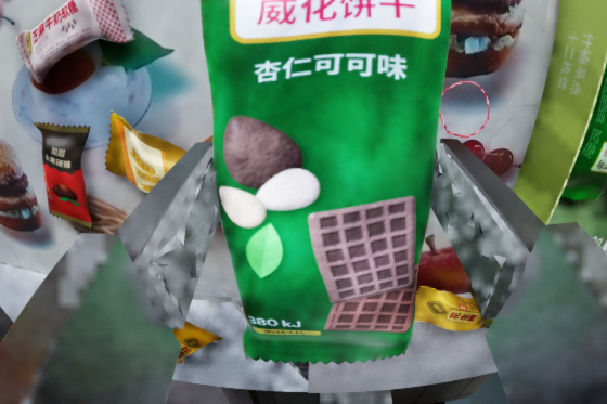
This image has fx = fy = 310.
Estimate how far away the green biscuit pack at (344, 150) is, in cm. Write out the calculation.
Actual size ≈ 4.7 cm
Endpoints: (212, 150), (435, 150)
Size in the image = 435 − 212 = 223 px
Depth = focal length × actual size ÷ size in the image = 310 × 4.7 ÷ 223 = 6.5 cm
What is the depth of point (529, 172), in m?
0.15
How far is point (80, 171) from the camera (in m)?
0.14
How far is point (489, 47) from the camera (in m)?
0.12
